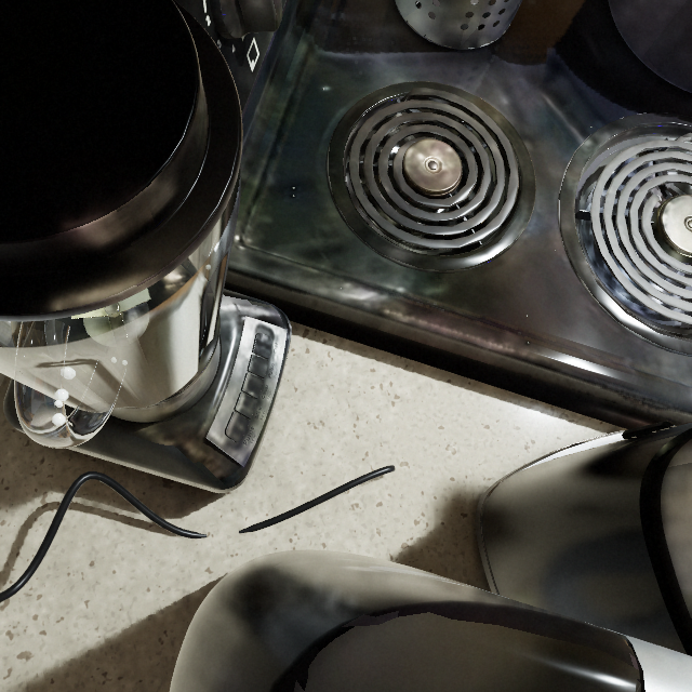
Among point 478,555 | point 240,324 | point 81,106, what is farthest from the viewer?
point 478,555

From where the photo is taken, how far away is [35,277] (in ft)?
0.746

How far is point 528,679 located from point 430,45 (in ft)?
2.015

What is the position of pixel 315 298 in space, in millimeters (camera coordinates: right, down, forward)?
(-25, -38, 571)

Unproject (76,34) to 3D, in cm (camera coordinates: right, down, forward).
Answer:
(-8.8, -10.1, 22.8)

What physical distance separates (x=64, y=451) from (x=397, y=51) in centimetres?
45.8

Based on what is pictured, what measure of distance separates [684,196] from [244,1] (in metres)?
0.446

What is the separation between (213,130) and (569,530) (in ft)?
1.022

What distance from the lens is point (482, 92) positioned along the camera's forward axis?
652 mm

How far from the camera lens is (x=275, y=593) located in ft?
0.713

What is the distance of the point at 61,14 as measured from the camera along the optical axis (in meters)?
0.229

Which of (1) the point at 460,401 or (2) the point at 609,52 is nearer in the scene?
(1) the point at 460,401

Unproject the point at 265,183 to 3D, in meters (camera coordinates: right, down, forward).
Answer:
(-0.068, -0.137, 0.592)

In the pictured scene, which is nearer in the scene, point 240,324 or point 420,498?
point 240,324

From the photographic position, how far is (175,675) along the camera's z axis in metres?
0.255

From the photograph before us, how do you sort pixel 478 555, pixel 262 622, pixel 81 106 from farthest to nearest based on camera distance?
1. pixel 478 555
2. pixel 81 106
3. pixel 262 622

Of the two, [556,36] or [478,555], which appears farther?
[556,36]

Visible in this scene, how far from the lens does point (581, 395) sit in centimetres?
62.1

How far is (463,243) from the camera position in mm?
591

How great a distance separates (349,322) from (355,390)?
6.0cm

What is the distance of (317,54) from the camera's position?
0.639 m

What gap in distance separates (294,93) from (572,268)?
288 mm

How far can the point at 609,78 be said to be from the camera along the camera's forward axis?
0.678 m
